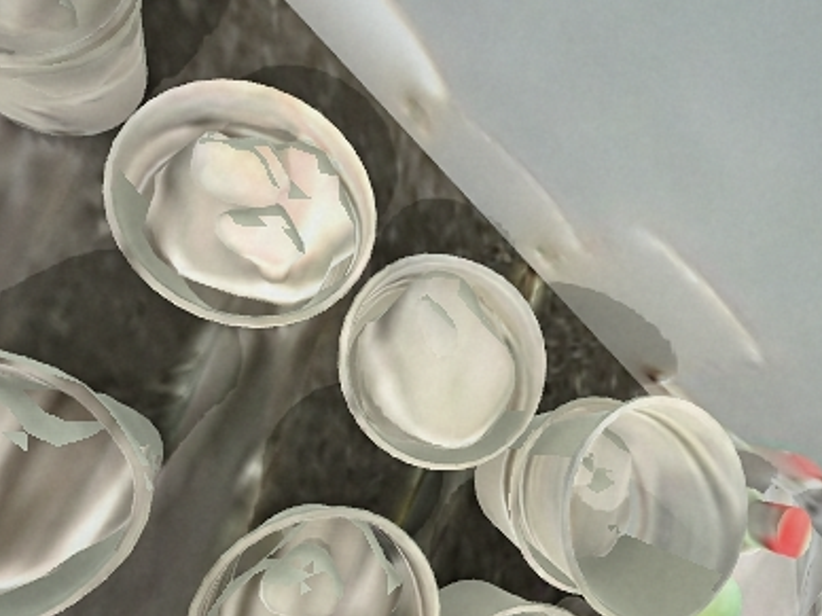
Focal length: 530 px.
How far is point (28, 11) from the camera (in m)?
0.114
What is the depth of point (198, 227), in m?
0.126
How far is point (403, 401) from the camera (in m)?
0.145
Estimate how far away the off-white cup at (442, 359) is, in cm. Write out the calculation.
True span ≈ 5.9 cm
Edge pixels: (442, 254), (442, 469)
Span in pixels = 469 - 254 = 215 px
Depth = focal length × true span / span in pixels = 530 × 5.9 / 215 = 14.5 cm
